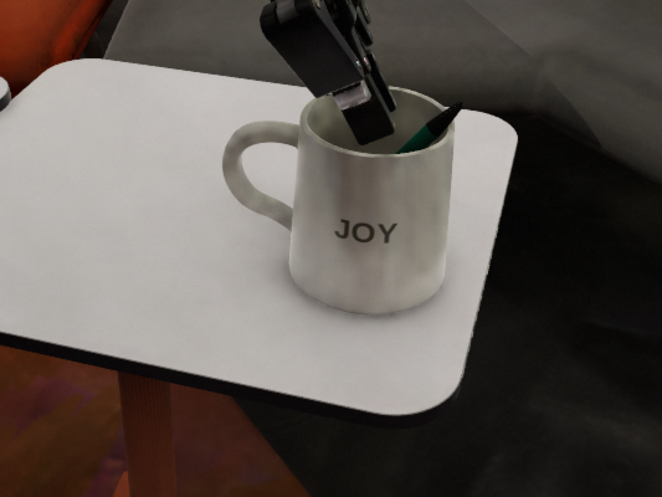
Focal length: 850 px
Are the camera and the point at (398,116) more than 1 metre apart? (yes/no) -> no
which is deeper the point at (165,270) or the point at (309,39) -> the point at (165,270)
Camera-to-point at (195,342) range? -> 0.482 metres
The point at (127,266) is how far from the camera? -> 0.535 metres
